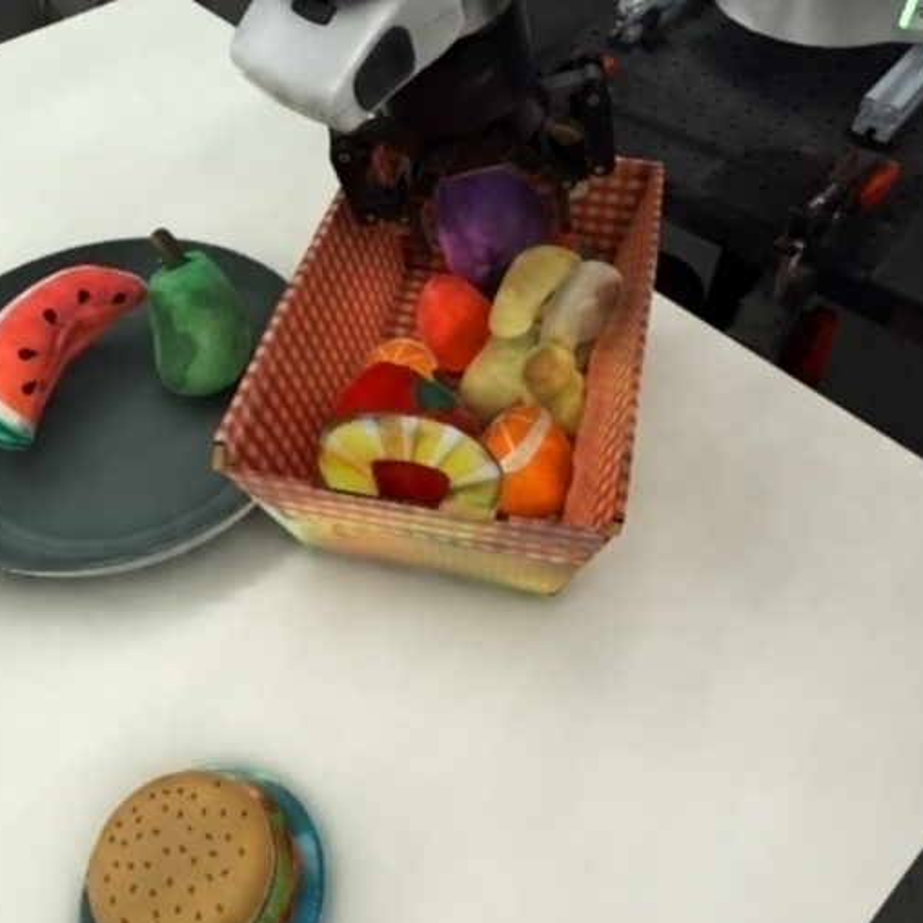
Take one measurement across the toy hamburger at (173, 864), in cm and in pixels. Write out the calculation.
Actual size ≈ 6.6 cm
Edges: (102, 828), (259, 907)
Size in the image = √((259 - 102)² + (907 - 828)²) = 176 px
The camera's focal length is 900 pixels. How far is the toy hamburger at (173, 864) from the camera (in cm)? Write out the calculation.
Depth = focal length × actual size / size in the image = 900 × 6.6 / 176 = 33.8 cm
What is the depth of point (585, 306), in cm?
47.7
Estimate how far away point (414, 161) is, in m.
0.458
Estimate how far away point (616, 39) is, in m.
0.714
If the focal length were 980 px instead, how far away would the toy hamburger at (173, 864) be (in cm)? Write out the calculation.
Depth = focal length × actual size / size in the image = 980 × 6.6 / 176 = 36.8 cm
